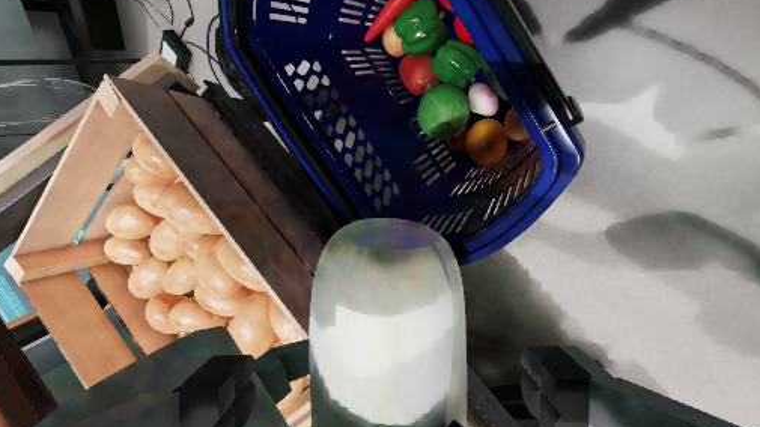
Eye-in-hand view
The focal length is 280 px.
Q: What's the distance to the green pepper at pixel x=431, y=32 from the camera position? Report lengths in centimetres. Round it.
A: 50
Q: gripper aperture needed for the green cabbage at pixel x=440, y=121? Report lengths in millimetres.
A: 95
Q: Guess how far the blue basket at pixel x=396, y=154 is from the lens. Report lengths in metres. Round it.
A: 0.51
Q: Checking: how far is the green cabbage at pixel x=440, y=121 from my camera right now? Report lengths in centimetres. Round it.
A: 52
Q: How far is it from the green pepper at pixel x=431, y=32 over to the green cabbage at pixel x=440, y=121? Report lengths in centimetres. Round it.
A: 15
